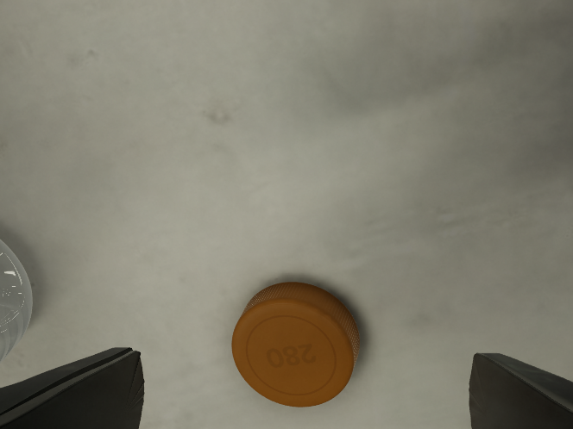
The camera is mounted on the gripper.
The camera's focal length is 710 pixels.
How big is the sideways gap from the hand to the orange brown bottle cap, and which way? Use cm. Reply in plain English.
The sideways correction needed to align the end effector with the orange brown bottle cap is 0.4cm to the left.
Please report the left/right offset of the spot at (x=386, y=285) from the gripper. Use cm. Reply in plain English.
The arm's lateral step to align the jaws with the spot at (x=386, y=285) is 2.3cm to the right.
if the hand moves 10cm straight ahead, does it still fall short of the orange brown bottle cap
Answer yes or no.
No.
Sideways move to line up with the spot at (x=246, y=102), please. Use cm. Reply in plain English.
Laterally, the spot at (x=246, y=102) lies away from the gripper tips by 1.9cm to the left.
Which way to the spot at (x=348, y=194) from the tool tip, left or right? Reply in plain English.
Measured against the claw, the spot at (x=348, y=194) lies right.
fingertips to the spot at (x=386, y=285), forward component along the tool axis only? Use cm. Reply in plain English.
Ignoring sideways offset, the spot at (x=386, y=285) is ahead of the fingertips along the tool axis by 6.6cm.
